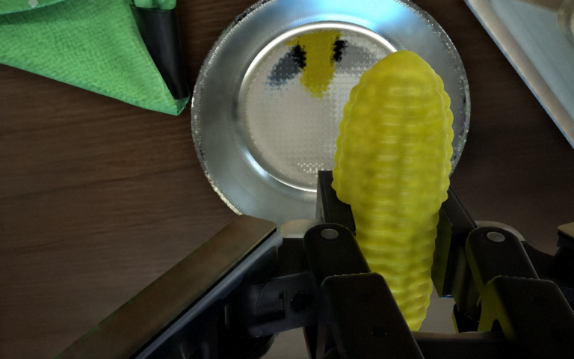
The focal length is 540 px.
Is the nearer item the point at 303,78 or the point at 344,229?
the point at 344,229

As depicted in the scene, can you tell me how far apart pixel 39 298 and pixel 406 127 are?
11.39 inches

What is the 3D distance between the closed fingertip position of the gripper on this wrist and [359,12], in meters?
0.12

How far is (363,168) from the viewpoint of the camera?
0.14 m

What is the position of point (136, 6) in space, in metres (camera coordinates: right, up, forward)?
(-0.068, 0.078, 0.243)

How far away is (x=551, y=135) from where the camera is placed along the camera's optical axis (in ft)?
0.96

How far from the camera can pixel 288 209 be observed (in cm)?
29.8

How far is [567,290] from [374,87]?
64mm

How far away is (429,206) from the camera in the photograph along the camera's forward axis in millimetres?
140

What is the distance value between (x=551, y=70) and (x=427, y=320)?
17.6cm

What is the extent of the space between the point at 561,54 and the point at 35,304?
0.32 metres

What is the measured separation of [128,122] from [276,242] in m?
0.19

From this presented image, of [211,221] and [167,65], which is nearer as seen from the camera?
[167,65]

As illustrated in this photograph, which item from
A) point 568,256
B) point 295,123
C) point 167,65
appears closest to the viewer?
point 568,256

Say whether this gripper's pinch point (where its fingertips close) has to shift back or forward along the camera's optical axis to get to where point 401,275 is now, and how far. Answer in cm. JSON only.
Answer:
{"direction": "back", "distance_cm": 2.6}

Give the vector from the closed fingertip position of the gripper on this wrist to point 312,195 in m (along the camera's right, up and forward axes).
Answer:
(-0.014, -0.003, 0.134)

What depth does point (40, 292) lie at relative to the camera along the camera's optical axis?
1.098ft

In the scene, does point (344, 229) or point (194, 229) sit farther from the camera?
point (194, 229)

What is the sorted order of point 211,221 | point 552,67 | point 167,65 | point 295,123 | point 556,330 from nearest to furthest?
1. point 556,330
2. point 552,67
3. point 167,65
4. point 295,123
5. point 211,221

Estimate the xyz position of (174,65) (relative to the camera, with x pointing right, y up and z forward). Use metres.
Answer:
(-0.054, 0.055, 0.260)

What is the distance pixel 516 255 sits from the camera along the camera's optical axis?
0.12 meters

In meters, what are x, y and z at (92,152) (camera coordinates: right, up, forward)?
(-0.107, 0.015, 0.295)

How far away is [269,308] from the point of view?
0.12m

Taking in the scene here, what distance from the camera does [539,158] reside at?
0.30m

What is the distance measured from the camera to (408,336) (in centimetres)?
8.7

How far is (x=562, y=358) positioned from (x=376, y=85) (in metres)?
0.07

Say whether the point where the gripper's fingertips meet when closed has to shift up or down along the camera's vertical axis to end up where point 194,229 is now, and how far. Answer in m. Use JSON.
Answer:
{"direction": "down", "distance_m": 0.024}
